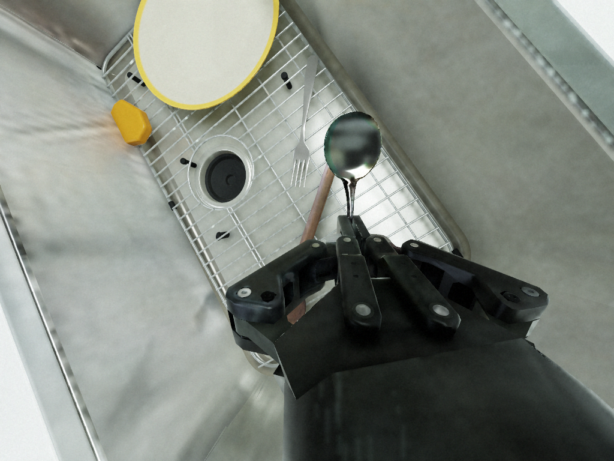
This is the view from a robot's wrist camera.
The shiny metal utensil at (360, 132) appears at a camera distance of 153mm.
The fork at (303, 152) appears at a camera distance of 344mm.
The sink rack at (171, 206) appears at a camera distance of 408mm.
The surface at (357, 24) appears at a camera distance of 251mm.
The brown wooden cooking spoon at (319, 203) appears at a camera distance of 335mm.
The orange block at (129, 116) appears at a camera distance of 406mm.
